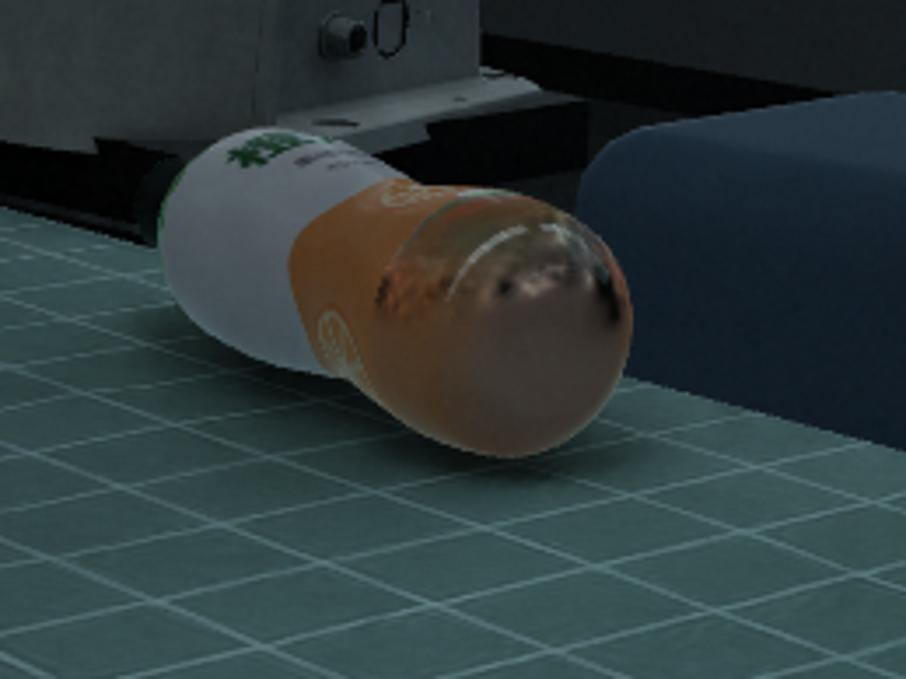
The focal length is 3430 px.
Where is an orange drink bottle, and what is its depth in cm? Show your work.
Position in the image: (432, 323)
Edges: (354, 384), (433, 185)
Apparent size = sqrt((433 - 354)**2 + (384 - 185)**2) = 214 px
Real size ~ 5.5 cm
Distance from the camera = focal length * real size / apparent size = 3430 * 5.5 / 214 = 88.2 cm
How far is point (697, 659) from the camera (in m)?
0.721
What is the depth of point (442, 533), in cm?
80.4
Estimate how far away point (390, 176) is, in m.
0.916
